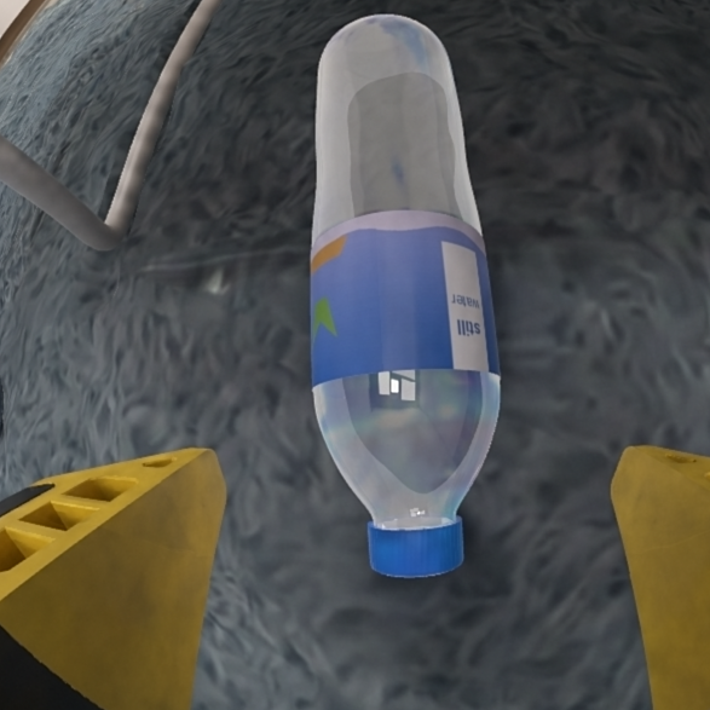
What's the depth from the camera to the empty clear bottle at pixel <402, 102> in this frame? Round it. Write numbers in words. twelve centimetres
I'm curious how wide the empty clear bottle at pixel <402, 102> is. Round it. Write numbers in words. five centimetres
